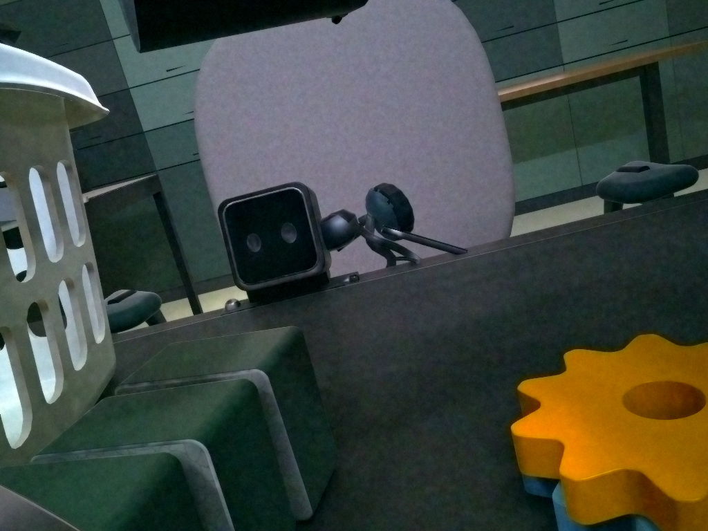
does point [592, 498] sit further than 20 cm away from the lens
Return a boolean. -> False
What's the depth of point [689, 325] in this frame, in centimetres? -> 16.9 cm.
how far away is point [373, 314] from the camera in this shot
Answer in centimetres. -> 24.2 cm.
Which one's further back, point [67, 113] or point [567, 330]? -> Point [67, 113].
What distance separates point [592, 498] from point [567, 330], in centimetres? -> 9.7 cm.
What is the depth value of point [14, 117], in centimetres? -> 17.6 cm.
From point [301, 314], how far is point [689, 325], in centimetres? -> 15.2 cm.
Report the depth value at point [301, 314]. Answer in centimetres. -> 26.6 cm.
